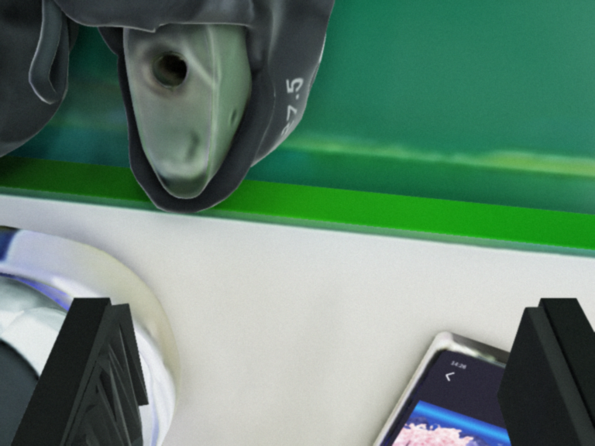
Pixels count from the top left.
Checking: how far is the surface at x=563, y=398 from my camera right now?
The surface at x=563, y=398 has a depth from the camera of 9.7 cm.

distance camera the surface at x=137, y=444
Relative to the camera, the surface at x=137, y=444 sits at a depth of 27.8 cm.

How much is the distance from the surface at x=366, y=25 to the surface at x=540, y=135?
A straight line from the surface at x=366, y=25 to the surface at x=540, y=135 would be 8.7 cm long.

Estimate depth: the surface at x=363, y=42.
From the viewpoint of this photo, the surface at x=363, y=42 is 25.4 cm away.

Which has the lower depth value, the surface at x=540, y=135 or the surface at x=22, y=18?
For the surface at x=540, y=135 versus the surface at x=22, y=18, closer to the camera is the surface at x=22, y=18.

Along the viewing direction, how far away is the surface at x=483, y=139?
From the look of it, the surface at x=483, y=139 is 26.8 cm from the camera.

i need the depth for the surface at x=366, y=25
From the viewpoint of this photo, the surface at x=366, y=25 is 25.1 cm away.

